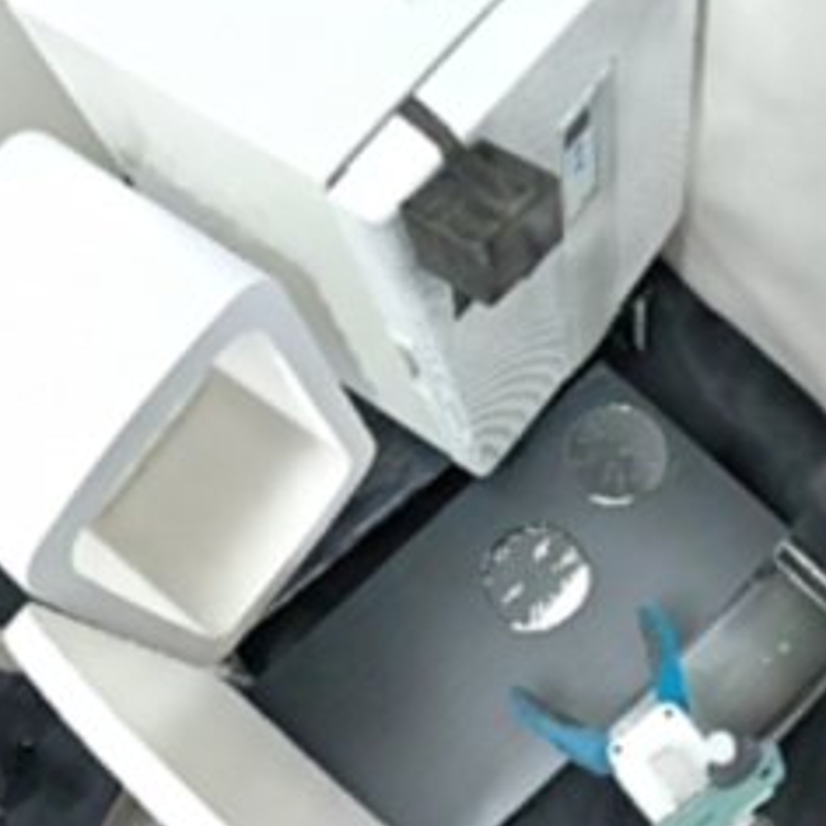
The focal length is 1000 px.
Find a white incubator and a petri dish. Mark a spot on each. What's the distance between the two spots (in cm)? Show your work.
White incubator: at (215, 19), depth ≈ 58.1 cm
Petri dish: at (551, 579), depth ≈ 89.0 cm
Offset across the image ≈ 46.9 cm
Depth offset = 89.0 - 58.1 = 30.9 cm
Total distance = sqrt(offset across the image^2 + depth offset^2) = sqrt(46.9^2 + 30.9^2) = 56.2 cm
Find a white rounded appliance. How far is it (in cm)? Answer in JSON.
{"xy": [155, 502], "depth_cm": 92.2}
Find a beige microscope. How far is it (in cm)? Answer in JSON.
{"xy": [57, 803], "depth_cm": 82.1}
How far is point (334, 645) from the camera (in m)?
0.888
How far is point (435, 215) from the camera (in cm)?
50.1
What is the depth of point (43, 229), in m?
0.650
